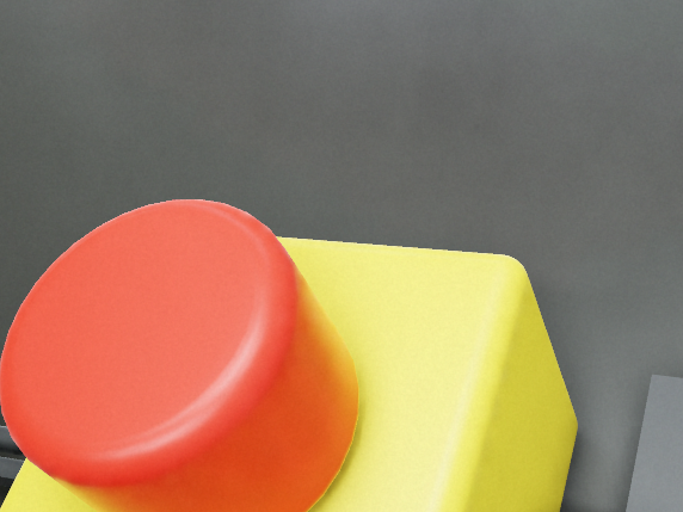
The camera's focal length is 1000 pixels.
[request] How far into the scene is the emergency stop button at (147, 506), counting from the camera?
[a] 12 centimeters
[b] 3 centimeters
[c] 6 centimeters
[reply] [a] 12 centimeters
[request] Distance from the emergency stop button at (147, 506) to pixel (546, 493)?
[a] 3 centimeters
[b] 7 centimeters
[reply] [b] 7 centimeters
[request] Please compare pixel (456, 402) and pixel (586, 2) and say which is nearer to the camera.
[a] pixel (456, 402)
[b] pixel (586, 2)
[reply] [a] pixel (456, 402)
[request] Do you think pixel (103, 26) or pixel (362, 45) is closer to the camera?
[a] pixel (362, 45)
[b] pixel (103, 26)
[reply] [a] pixel (362, 45)
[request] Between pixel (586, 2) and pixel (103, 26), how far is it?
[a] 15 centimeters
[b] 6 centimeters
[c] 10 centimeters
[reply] [a] 15 centimeters
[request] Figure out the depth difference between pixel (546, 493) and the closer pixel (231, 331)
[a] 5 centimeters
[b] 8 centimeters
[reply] [a] 5 centimeters
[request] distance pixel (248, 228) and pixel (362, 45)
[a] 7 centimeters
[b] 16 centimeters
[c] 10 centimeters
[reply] [b] 16 centimeters
